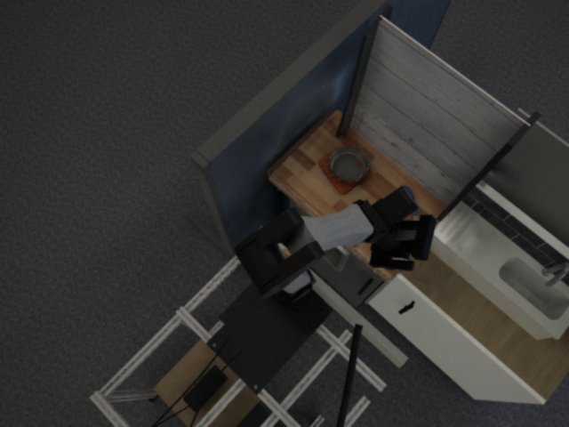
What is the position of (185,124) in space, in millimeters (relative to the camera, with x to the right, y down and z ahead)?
(-396, -357, 1991)

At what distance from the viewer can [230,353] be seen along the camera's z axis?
3.694 feet

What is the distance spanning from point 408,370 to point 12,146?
1.707 m

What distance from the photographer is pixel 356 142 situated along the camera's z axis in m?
1.304

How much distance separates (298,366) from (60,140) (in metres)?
1.258

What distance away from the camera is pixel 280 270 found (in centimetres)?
76.1

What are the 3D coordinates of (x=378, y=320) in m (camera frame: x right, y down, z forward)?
(0.329, 0.375, 1.747)

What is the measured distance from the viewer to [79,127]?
1982mm

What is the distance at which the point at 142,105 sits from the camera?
6.618 ft

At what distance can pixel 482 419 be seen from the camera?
1.646 metres

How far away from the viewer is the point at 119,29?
213.6 cm

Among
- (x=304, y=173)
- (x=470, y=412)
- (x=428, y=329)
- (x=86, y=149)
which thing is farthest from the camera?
(x=86, y=149)

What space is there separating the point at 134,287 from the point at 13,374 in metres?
0.479

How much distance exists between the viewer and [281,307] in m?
1.159

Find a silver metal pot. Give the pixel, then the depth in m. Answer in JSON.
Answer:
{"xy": [343, 174], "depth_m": 1.265}

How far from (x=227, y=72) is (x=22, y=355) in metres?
1.307

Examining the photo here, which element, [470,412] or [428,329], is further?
[470,412]

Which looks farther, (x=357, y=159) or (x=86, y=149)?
(x=86, y=149)
